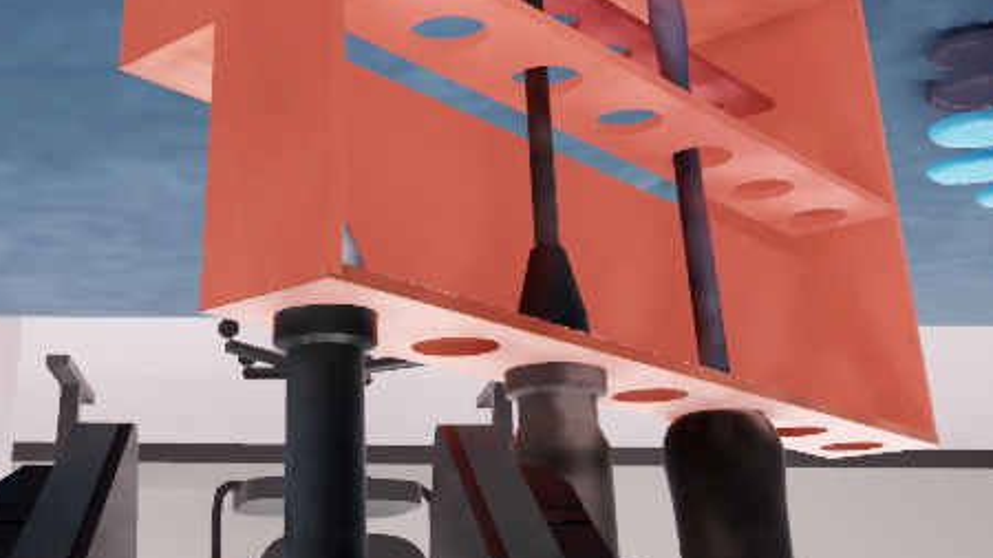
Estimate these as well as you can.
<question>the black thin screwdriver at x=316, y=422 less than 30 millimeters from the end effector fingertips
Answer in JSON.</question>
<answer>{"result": true}</answer>
